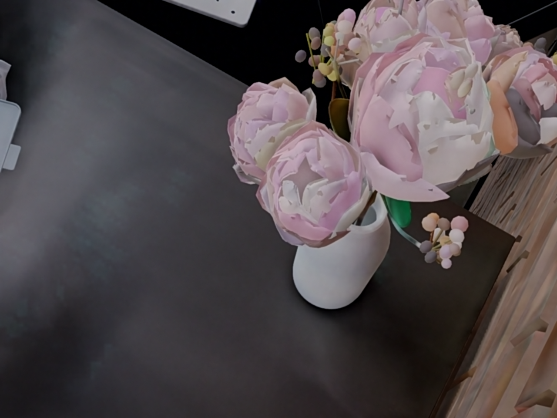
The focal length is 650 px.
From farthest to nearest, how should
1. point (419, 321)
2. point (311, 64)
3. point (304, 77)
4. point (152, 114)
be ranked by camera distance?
point (304, 77)
point (152, 114)
point (419, 321)
point (311, 64)

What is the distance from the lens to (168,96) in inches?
24.43

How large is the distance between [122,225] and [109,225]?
11mm

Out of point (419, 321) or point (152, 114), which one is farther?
point (152, 114)

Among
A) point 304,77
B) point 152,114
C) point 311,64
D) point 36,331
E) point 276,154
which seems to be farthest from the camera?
point 304,77

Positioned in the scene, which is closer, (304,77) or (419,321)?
(419,321)

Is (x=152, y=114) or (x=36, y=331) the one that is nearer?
(x=36, y=331)

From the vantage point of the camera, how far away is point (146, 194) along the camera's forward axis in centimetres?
56.9

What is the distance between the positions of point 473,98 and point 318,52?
876 millimetres

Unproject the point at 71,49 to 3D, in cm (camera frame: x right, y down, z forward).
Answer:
(-20.4, -15.7, 63.5)

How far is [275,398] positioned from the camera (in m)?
0.50

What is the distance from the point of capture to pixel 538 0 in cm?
76.6

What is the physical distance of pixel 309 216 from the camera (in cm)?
25.8

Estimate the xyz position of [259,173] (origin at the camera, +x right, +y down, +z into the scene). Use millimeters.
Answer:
(-8, -16, 287)

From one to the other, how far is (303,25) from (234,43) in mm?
140

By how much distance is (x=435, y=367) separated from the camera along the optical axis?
0.52m

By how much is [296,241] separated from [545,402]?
0.18 metres

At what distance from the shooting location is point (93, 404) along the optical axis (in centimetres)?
48.2

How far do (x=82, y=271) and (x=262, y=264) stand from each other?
0.15m

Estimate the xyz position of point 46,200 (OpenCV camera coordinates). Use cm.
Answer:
(-20.0, -0.7, 55.6)

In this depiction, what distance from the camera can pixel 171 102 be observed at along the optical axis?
61.7cm

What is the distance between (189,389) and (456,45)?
1.080 feet

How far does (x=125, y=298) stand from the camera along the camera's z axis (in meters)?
0.52
